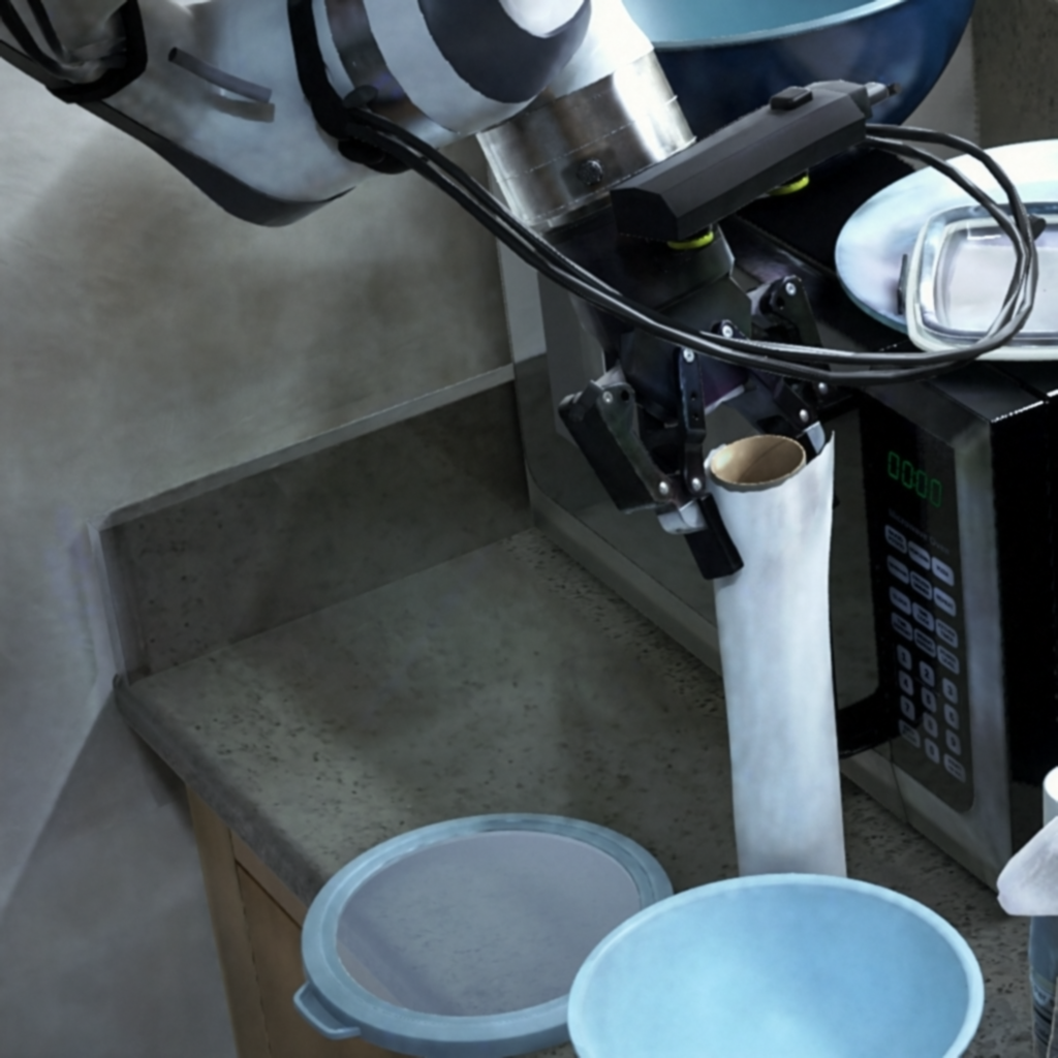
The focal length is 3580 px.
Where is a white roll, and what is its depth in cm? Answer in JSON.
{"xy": [791, 558], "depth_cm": 159.9}
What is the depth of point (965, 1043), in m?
1.542
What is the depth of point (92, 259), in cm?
192.2
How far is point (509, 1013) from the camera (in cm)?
170.4
